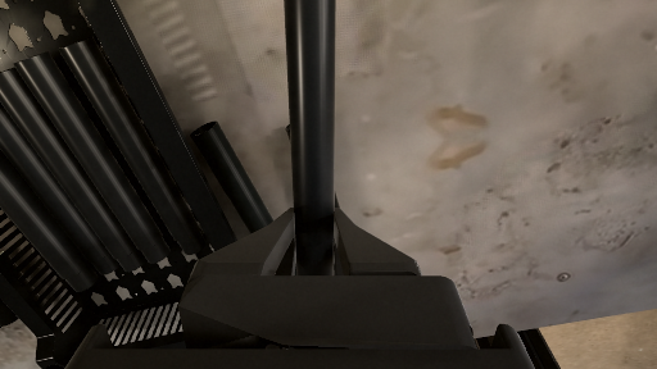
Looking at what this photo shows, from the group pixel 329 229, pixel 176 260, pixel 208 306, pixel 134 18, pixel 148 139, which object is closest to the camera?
pixel 208 306

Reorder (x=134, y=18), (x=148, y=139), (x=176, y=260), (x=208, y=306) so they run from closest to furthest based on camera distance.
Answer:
(x=208, y=306) → (x=134, y=18) → (x=148, y=139) → (x=176, y=260)

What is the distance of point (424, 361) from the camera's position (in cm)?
8.6

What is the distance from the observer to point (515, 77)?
230mm

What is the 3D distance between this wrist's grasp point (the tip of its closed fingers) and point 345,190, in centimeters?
8.0

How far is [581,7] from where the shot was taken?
212mm

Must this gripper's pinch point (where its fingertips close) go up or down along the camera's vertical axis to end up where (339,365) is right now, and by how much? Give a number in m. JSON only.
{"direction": "down", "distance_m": 0.022}

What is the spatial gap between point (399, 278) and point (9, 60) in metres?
0.243

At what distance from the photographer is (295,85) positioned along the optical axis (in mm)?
145

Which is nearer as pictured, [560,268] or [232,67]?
[232,67]

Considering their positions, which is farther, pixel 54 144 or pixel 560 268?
pixel 560 268

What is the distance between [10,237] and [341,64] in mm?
240

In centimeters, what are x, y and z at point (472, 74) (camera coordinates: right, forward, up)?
(8.0, 22.9, 6.1)

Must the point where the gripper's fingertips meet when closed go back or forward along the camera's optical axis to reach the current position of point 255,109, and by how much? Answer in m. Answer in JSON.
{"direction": "forward", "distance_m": 0.051}

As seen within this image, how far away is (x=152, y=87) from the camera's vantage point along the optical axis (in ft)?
0.657

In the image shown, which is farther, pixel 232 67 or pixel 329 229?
pixel 232 67

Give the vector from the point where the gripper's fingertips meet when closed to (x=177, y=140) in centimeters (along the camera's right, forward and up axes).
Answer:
(-7.2, 2.5, 3.9)

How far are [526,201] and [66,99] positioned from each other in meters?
0.279

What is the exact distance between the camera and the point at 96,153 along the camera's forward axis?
0.234 metres

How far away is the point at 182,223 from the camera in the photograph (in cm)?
25.7

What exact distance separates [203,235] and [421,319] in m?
0.215

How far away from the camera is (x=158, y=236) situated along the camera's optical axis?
268 mm

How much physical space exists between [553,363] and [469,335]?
0.548 m

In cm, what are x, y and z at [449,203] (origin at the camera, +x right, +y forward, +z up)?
(7.9, 27.1, -1.2)

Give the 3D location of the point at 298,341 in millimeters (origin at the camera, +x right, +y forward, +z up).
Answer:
(-7, 91, -35)

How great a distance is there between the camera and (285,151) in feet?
0.829

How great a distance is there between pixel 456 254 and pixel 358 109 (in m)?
0.128
